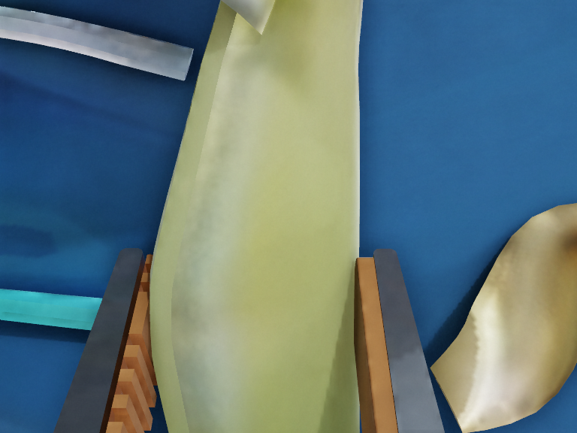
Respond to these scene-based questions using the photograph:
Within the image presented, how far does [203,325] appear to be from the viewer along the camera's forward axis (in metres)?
0.09

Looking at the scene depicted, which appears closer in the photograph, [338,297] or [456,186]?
[338,297]

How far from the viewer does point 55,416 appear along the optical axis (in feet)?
0.42

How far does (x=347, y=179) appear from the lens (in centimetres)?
9.4

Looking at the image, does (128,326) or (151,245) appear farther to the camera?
(151,245)

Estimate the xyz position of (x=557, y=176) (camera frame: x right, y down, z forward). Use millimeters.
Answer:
(58, -9, 122)

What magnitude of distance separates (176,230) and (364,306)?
0.106ft

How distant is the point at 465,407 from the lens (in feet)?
0.36

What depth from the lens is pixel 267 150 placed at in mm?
82

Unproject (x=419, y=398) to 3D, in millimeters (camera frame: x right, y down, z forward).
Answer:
(18, 26, 80)

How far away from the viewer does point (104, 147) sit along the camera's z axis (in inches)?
4.77

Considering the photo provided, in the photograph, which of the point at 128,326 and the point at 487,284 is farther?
the point at 487,284

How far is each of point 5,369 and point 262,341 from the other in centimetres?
7.0

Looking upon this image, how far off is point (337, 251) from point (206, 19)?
0.191 feet

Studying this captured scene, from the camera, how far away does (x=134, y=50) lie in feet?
0.35

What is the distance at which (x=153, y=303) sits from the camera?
0.09m

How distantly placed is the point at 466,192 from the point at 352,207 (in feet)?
0.12
